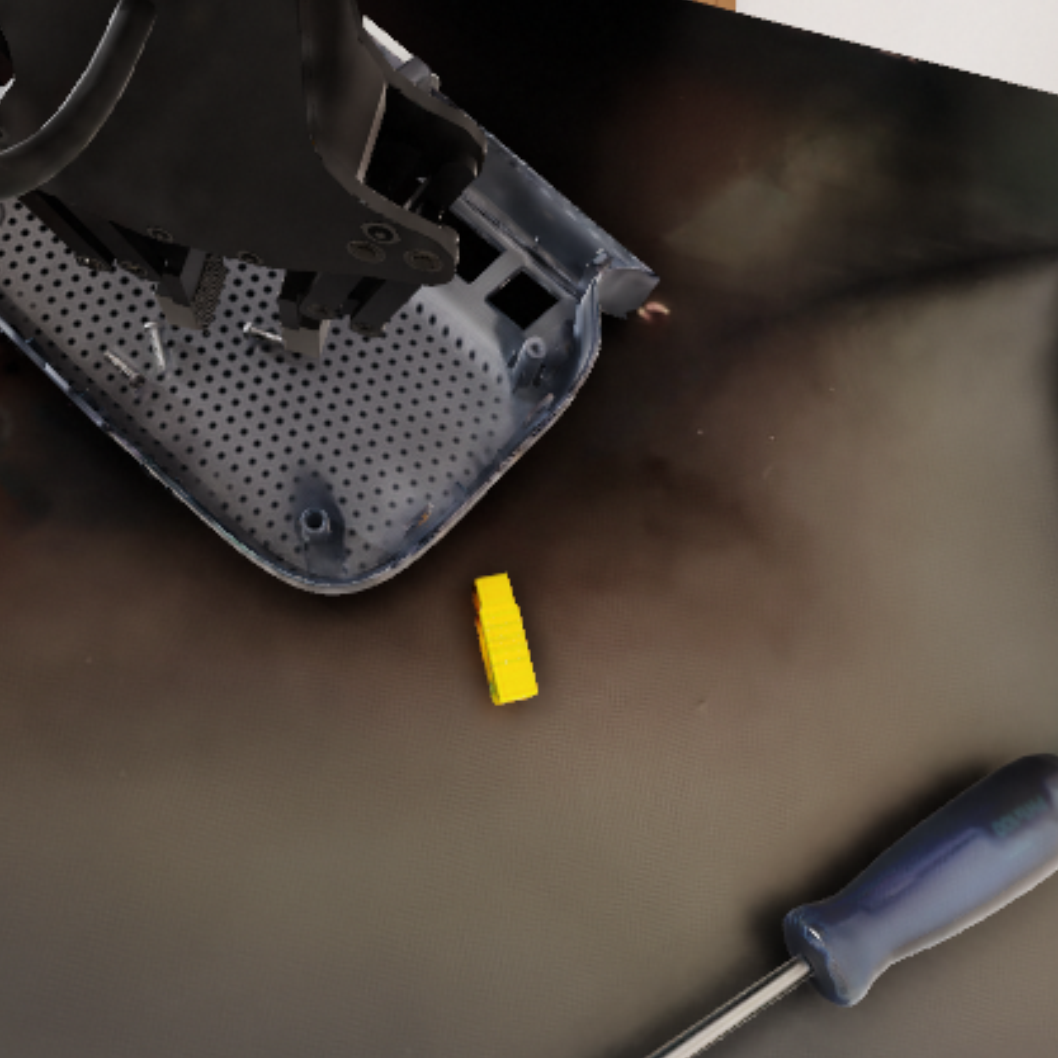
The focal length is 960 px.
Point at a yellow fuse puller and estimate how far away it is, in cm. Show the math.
Pixel: (498, 627)
Endpoints: (487, 576), (516, 699)
Apparent size = √((516 - 487)² + (699 - 576)²) = 126 px
Actual size ≈ 3.1 cm
Depth = focal length · actual size / apparent size = 960 · 3.1 / 126 = 23.6 cm
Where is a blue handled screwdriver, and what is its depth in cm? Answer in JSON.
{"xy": [1049, 792], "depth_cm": 23.0}
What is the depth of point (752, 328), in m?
0.287
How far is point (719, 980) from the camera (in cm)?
22.5
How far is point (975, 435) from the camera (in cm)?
28.9
